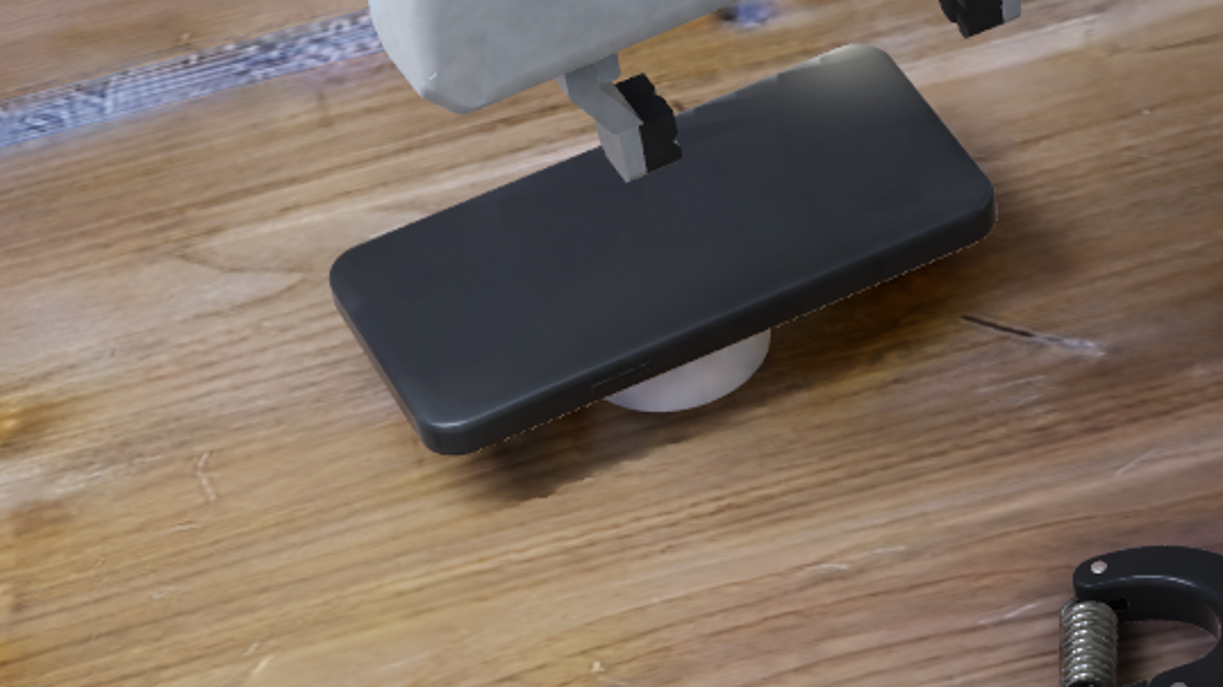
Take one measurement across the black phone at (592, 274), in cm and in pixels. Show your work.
Actual size ≈ 16.9 cm
Endpoints: (372, 366), (947, 126)
Size in the image = sqrt((947 - 372)^2 + (366 - 126)^2) = 623 px
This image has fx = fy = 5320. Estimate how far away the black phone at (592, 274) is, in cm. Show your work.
Depth = focal length * actual size / size in the image = 5320 * 16.9 / 623 = 144.3 cm
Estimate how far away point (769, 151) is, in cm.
143.5
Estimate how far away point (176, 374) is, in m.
1.47
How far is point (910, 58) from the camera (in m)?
1.51
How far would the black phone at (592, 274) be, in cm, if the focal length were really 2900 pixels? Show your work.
Depth = focal length * actual size / size in the image = 2900 * 16.9 / 623 = 78.7 cm
